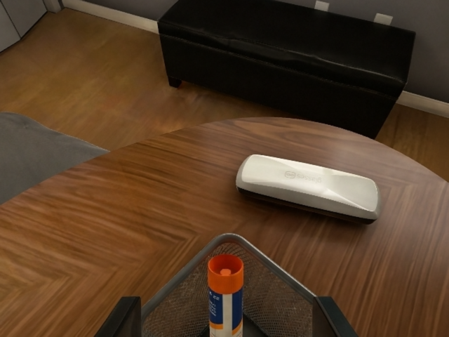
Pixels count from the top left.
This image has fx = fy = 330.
The vertical component of the grey mesh penholder seen at x=248, y=328's offset from the gripper axis, in the wrist image, is 102 millimeters down.
In the tool frame, the glasses case seen at x=284, y=186 is offset from the fingertips by 67 millimeters to the right, 21 millimeters up and 237 millimeters forward.
The arm's lateral step to align the jaws with the orange capped glue stick seen at x=229, y=281 is 3 millimeters to the right.
Seen from the wrist camera, the grey mesh penholder seen at x=248, y=328 is offset from the fingertips by 22 millimeters to the right.
For the fingertips to be even with the orange capped glue stick seen at x=229, y=281, the arm must advance 97 millimeters.
